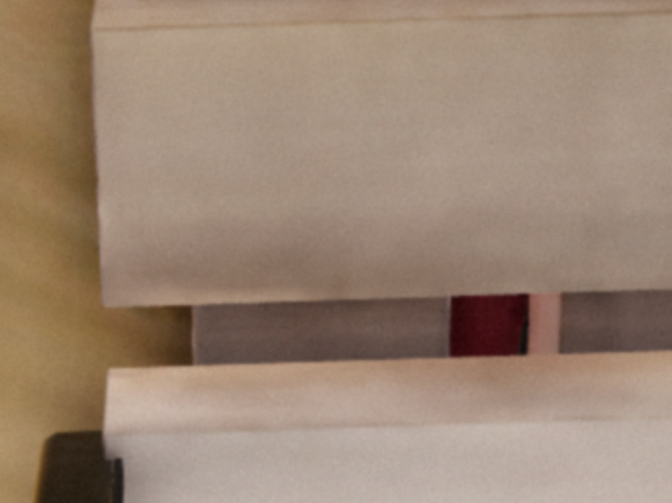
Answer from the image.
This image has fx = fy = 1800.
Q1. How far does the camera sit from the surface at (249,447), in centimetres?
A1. The surface at (249,447) sits about 15.1 centimetres away.

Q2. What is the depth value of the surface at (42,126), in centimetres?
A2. The depth is 17.9 centimetres.

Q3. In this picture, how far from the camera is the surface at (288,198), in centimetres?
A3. Depth: 15.2 centimetres.

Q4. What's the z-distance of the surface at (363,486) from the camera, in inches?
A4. About 6.0 inches.

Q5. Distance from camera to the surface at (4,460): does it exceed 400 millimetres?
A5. no

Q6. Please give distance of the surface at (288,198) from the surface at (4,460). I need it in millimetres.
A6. Estimated: 56 millimetres.

